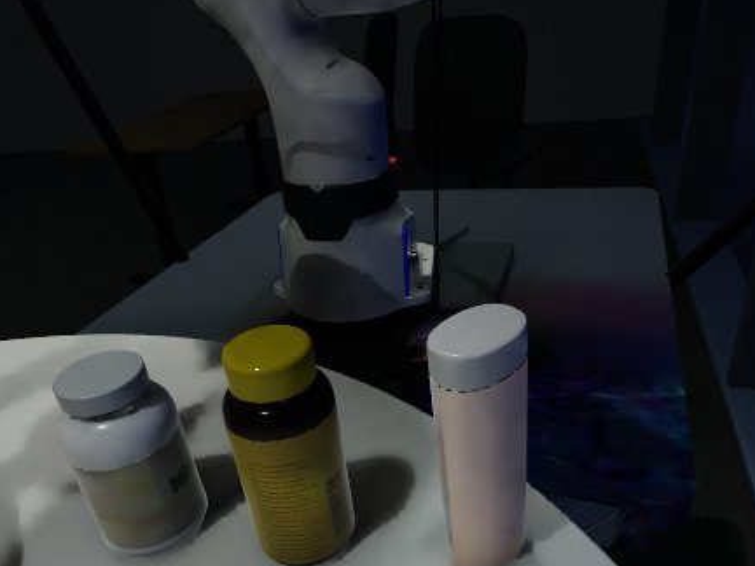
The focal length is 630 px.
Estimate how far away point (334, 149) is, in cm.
58.8
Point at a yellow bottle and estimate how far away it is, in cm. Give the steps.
Position in the image: (304, 514)
Edge pixels: (241, 483), (344, 459)
Apparent size = √((344 - 241)² + (483 - 459)²) = 106 px
Actual size ≈ 4.8 cm
Distance = focal length × actual size / apparent size = 630 × 4.8 / 106 = 28.5 cm
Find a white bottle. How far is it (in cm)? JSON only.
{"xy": [135, 469], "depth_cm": 29.4}
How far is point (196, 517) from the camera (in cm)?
33.2
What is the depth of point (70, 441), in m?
0.287
